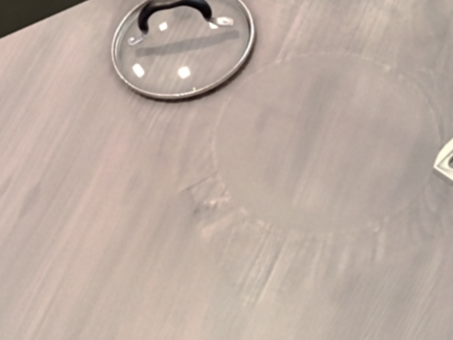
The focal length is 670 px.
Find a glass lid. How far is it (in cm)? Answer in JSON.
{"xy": [177, 38], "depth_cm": 65.5}
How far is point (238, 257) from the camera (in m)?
0.54
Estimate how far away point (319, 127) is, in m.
0.59
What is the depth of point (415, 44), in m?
0.61
